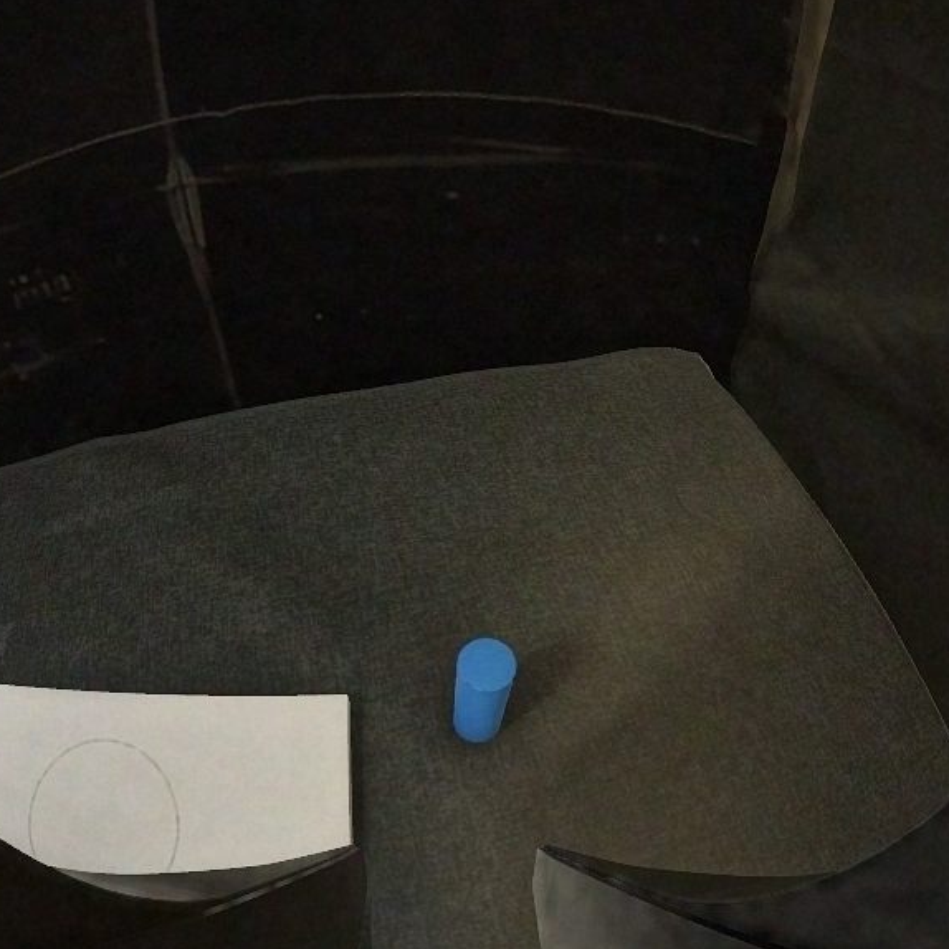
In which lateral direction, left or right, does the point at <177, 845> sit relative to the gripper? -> Left.
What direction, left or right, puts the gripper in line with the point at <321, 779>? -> Left.
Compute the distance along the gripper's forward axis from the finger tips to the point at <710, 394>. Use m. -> About 0.23 metres.
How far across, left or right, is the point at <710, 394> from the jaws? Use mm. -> Right: 145 millimetres.
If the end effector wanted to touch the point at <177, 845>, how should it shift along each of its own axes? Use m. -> Left: 0.09 metres, then down: 0.05 metres, then forward: 0.04 metres.
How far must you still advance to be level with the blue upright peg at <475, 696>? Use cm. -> About 6 centimetres.
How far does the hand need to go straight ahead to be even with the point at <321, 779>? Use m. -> About 0.07 metres.
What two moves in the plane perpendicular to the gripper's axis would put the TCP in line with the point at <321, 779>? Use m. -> Left: 0.04 metres, then down: 0.04 metres.
